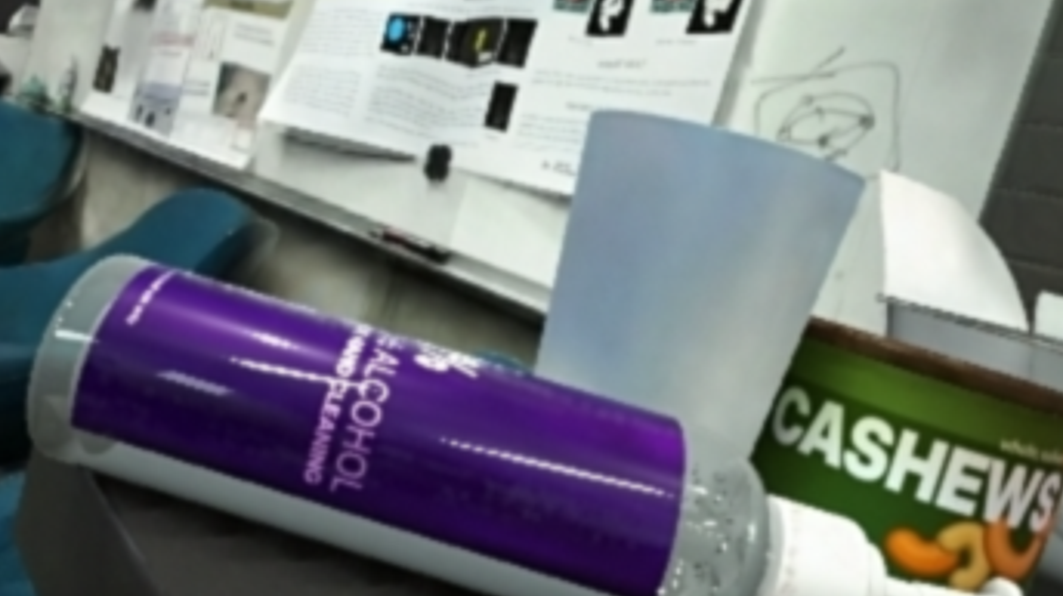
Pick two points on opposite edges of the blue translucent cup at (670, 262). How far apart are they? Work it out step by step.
Actual span ≈ 7.9 cm
Edge pixels: (566, 223), (809, 316)
Span in pixels = √((809 − 566)² + (316 − 223)²) = 260 px
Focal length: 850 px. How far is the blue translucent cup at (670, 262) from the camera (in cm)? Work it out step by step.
Depth = focal length × actual span / span in pixels = 850 × 7.9 / 260 = 25.8 cm
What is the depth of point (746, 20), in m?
0.960
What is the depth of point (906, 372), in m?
0.256
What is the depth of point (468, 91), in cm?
130.9
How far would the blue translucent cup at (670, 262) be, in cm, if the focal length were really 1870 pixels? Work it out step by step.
Depth = focal length × actual span / span in pixels = 1870 × 7.9 / 260 = 56.8 cm
